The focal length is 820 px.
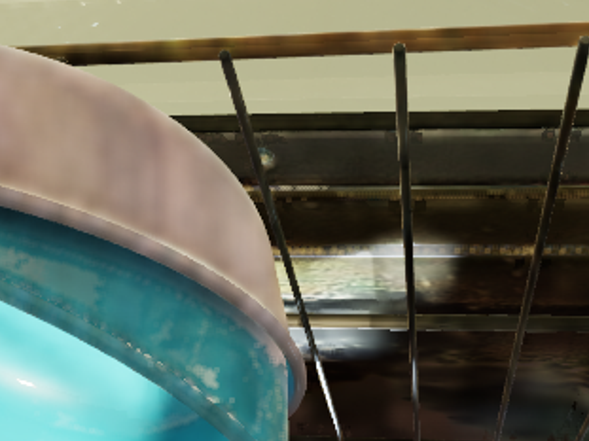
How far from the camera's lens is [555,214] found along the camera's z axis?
277 millimetres

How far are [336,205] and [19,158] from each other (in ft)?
0.617

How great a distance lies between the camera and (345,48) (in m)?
0.126

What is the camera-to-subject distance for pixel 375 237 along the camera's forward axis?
29.7 centimetres

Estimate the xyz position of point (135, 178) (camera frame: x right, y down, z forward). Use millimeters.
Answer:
(-21, -6, 111)

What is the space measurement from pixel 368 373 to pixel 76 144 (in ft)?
1.023

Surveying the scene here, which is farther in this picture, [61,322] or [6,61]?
[6,61]

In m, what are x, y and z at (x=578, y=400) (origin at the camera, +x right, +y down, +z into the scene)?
(0.140, 0.089, 0.401)

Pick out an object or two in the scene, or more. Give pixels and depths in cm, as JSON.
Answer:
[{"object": "pink bowl", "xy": [8, 137], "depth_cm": 10.4}]

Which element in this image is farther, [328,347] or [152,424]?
[328,347]

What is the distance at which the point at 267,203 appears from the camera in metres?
0.162

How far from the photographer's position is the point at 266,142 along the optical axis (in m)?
0.262

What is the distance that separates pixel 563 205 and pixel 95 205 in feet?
0.669

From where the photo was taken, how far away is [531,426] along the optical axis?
436mm

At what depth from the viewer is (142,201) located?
0.109 m

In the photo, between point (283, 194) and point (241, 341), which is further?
point (283, 194)

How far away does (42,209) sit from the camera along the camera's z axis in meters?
0.097

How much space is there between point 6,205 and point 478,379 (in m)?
0.333
